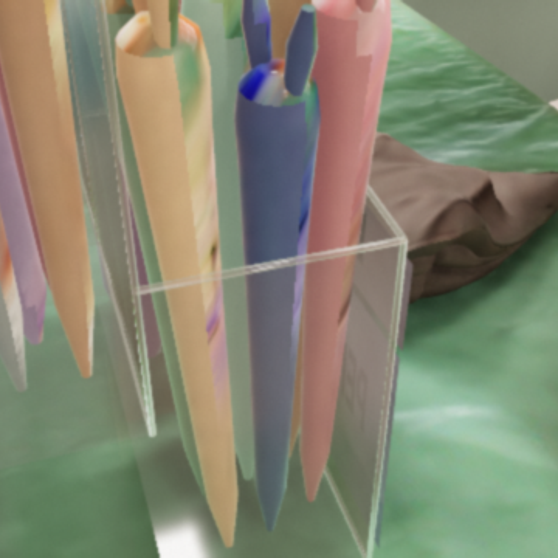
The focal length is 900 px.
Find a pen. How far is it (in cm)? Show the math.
Pixel: (169, 140)
Endpoints: (133, 145), (212, 127)
Apparent span = √((212 - 133)² + (145 - 127)²) = 81 px
Actual span ≈ 1.2 cm
Depth = focal length · actual span / apparent span = 900 · 1.2 / 81 = 13.3 cm
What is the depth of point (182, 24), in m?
0.125
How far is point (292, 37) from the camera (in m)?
0.126
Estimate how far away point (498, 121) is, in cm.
39.5
